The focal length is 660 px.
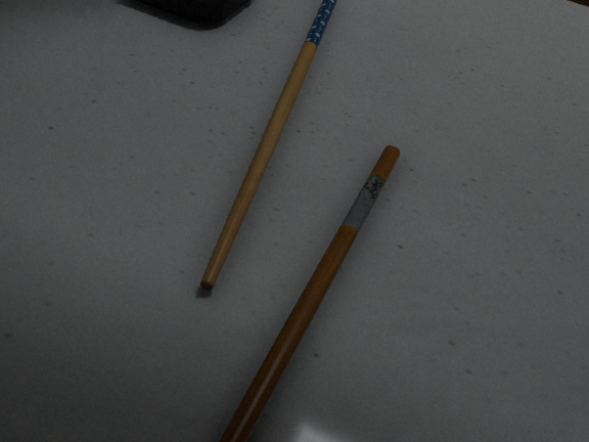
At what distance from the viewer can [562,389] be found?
0.660ft

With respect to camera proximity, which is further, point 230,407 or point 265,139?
point 265,139

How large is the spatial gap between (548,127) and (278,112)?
0.131m

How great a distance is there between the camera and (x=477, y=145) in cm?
29.2

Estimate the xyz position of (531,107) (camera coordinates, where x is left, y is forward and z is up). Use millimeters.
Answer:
(-114, 324, 55)

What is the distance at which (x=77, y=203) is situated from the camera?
0.225 metres

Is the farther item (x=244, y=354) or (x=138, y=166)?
(x=138, y=166)

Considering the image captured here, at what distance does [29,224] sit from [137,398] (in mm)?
75

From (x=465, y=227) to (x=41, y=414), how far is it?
15.9cm

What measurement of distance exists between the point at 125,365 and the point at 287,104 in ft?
0.457

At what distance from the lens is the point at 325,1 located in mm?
360

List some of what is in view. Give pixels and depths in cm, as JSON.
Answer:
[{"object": "brown chopstick", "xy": [322, 277], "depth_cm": 21.0}]

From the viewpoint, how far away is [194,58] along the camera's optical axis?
0.308 meters

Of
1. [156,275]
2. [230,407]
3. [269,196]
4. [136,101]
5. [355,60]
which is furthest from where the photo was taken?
[355,60]

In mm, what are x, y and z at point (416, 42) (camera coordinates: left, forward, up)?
(-65, 357, 95)

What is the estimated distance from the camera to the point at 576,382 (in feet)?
0.670

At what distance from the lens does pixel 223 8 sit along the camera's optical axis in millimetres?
329

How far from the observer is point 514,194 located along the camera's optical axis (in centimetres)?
27.0
